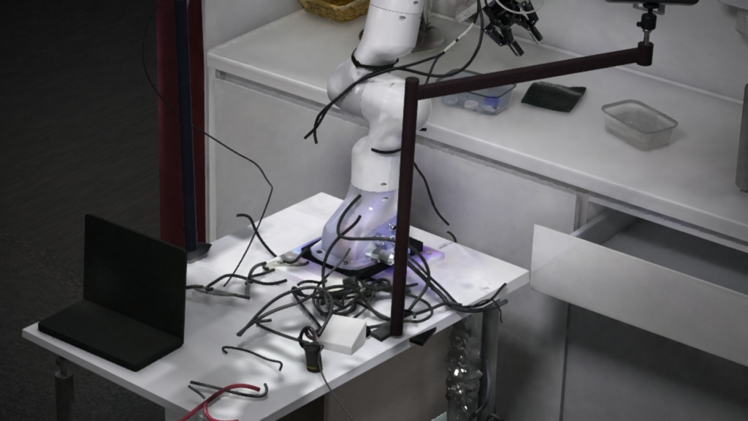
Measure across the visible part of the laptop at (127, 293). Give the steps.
Real span ≈ 25.6 cm
Edges: (100, 357), (152, 236)
Span in pixels = √((152 - 100)² + (357 - 236)²) = 132 px
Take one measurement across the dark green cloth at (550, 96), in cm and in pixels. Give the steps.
Real span ≈ 12.7 cm
Edges: (525, 93), (579, 100)
Span in pixels = √((579 - 525)² + (100 - 93)²) = 54 px
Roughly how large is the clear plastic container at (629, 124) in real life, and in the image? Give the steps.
Real span ≈ 18.2 cm
Edges: (601, 106), (670, 140)
Span in pixels = √((670 - 601)² + (140 - 106)²) = 77 px
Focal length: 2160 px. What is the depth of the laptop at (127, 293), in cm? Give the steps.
Distance = focal length · real span / span in pixels = 2160 · 25.6 / 132 = 418.9 cm
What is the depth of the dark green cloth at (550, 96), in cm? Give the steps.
Distance = focal length · real span / span in pixels = 2160 · 12.7 / 54 = 508.0 cm
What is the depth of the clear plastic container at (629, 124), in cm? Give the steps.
Distance = focal length · real span / span in pixels = 2160 · 18.2 / 77 = 510.5 cm
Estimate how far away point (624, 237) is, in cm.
487.7
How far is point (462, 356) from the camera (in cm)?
453.6
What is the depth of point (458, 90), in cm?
409.6
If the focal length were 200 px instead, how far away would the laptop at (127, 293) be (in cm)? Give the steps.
Distance = focal length · real span / span in pixels = 200 · 25.6 / 132 = 38.8 cm
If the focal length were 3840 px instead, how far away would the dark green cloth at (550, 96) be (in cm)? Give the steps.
Distance = focal length · real span / span in pixels = 3840 · 12.7 / 54 = 903.1 cm
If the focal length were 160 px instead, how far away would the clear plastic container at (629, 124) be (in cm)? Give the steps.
Distance = focal length · real span / span in pixels = 160 · 18.2 / 77 = 37.8 cm
